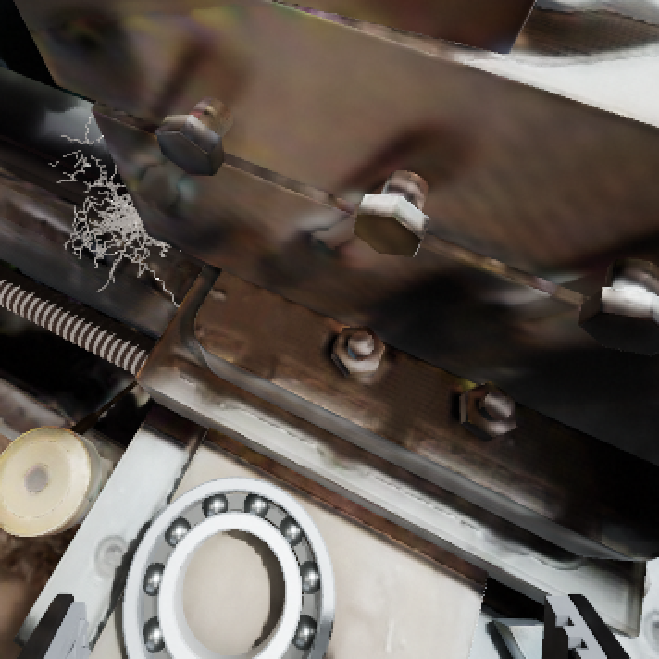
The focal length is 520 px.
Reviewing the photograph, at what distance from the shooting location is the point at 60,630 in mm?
95

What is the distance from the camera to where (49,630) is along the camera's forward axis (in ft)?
0.309

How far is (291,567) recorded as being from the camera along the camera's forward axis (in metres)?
0.198

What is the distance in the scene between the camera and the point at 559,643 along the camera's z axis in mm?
103

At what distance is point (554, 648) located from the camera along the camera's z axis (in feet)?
0.345

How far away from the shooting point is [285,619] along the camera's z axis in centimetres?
19.4

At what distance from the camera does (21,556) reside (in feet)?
2.854

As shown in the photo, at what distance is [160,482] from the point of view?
0.774 ft
